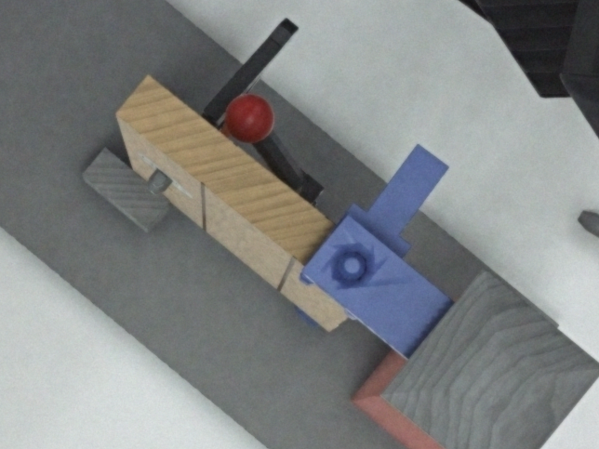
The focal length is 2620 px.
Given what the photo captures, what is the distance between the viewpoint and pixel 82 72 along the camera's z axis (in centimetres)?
101.0

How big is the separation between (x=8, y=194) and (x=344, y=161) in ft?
0.426

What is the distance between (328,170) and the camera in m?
1.011

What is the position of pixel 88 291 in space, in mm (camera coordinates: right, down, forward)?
(-81, 26, 1004)

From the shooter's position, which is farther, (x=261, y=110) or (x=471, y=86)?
(x=471, y=86)

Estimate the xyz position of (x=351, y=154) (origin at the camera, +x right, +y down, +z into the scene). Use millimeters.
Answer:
(20, -27, 1012)

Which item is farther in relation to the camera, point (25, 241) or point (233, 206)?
point (25, 241)

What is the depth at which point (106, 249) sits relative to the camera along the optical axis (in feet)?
3.299

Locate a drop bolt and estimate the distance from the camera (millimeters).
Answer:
[244, 120], 833 millimeters

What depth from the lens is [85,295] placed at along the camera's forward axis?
3.293ft

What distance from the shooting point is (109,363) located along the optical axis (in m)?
1.013

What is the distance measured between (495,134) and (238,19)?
0.110m

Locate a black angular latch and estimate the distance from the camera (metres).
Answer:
[257, 65], 0.883 metres

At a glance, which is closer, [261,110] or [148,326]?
[261,110]

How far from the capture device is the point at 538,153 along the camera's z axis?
3.362 ft

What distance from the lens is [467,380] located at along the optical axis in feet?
2.474

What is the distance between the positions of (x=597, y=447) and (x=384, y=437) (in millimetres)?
84

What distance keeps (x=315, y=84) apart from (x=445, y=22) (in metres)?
0.057

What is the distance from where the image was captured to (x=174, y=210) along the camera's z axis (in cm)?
100.7
